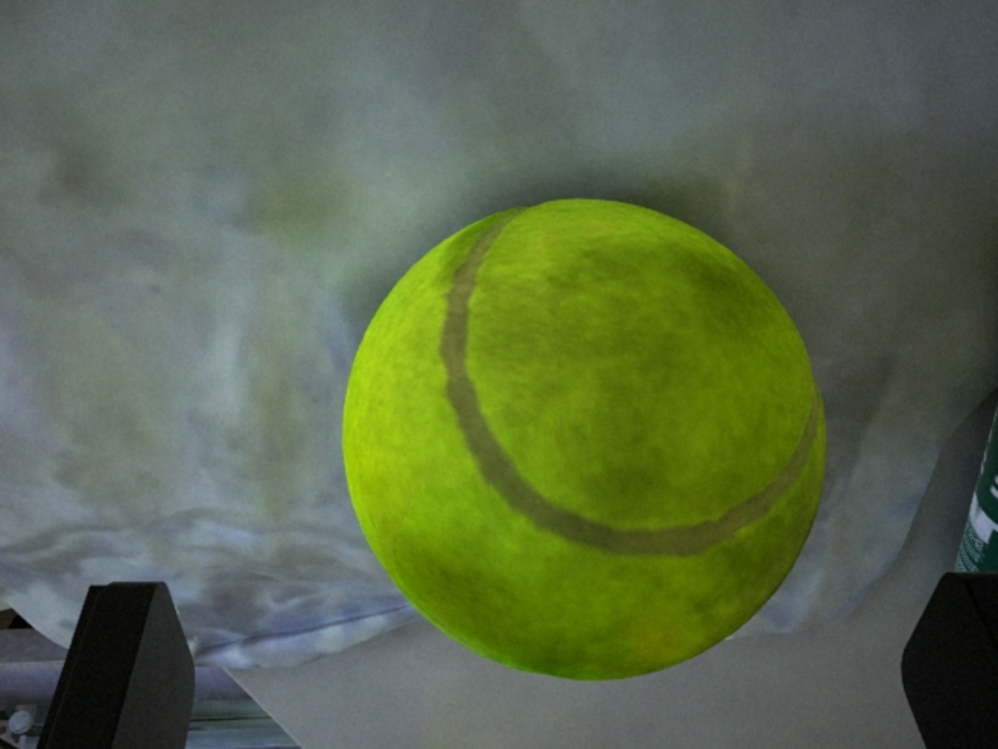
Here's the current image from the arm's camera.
Query: Can you tell me the distance from the gripper's fingers to point (134, 468) (inches)? Round it. Tell me briefly.
Result: Roughly 3 inches.
Query: whats the distance to point (954, 293) from the gripper fingers
(in inches) Round it. Tell me briefly.
Result: The gap is 3 inches.
Query: Estimate depth: point (376, 329). (in inches) Round it. Tell me briefly.
Result: That's 5 inches.
Query: Check whether the end effector's approach axis comes within 2 inches of point (376, 329). Answer yes or no.
Result: yes
